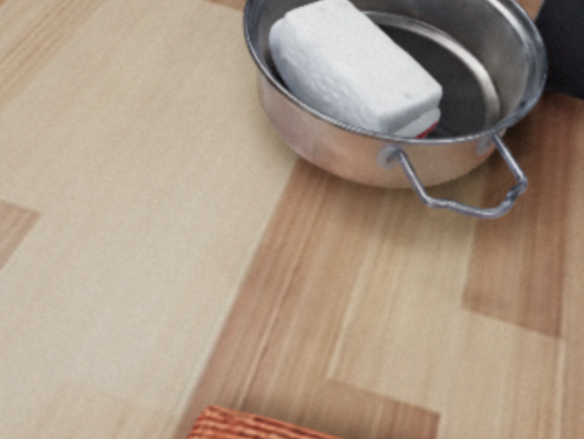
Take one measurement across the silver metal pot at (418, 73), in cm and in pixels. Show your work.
True size ≈ 9.5 cm
Edge pixels: (244, 14), (529, 111)
Size in the image = √((529 - 244)² + (111 - 14)²) = 301 px
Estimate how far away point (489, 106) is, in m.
0.245
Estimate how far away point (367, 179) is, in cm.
20.7
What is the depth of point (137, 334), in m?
0.171
